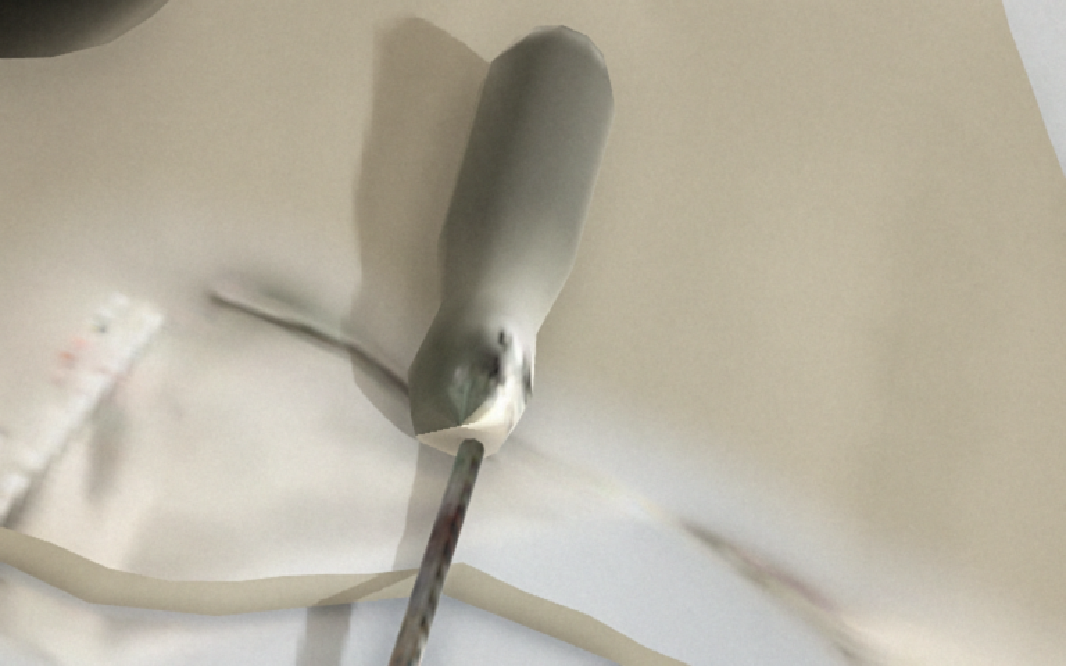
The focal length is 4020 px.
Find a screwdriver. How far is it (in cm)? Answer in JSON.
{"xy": [482, 322], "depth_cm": 50.2}
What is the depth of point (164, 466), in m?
0.475
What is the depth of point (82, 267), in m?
0.495
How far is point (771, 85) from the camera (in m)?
0.591
